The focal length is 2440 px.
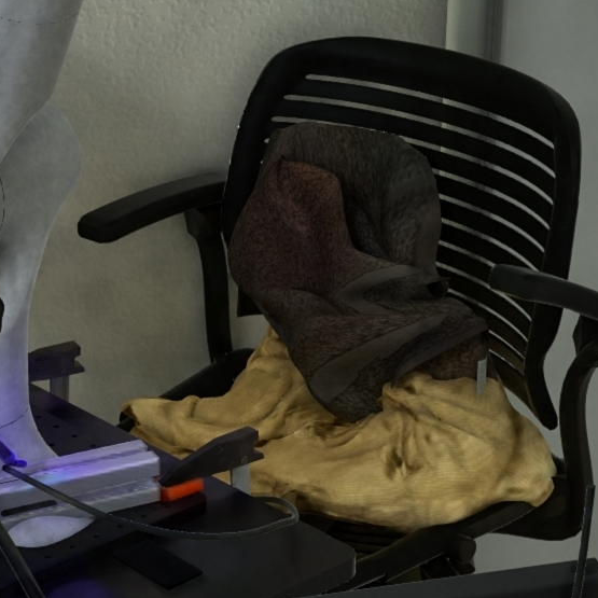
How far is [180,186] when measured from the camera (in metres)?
2.800

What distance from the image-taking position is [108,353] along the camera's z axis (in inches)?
115.08

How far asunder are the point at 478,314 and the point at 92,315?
48.3 centimetres

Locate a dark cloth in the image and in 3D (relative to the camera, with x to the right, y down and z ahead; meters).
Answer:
[349, 302], at (0.055, 0.004, 2.670)

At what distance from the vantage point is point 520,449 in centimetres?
260.9

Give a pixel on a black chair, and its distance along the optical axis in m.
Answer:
[420, 65], 2.732 m

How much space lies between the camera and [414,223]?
2.725m

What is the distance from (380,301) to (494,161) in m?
0.197

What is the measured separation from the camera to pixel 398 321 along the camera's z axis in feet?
8.572

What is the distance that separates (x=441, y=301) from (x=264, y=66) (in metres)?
0.385

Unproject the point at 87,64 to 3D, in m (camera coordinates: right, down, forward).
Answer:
(-0.239, -0.266, 2.769)

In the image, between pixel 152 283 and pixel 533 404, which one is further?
pixel 152 283

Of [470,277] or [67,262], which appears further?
[470,277]

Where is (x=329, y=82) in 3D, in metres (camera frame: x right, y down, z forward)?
(0.034, -0.246, 2.772)

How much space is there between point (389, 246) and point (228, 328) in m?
0.289

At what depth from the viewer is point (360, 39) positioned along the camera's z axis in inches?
108.59

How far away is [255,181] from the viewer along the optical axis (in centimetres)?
280.1

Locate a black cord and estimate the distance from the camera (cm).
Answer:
(5,544), 186.9 cm

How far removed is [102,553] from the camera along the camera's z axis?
1.975 metres

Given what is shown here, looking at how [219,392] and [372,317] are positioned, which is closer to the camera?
[372,317]
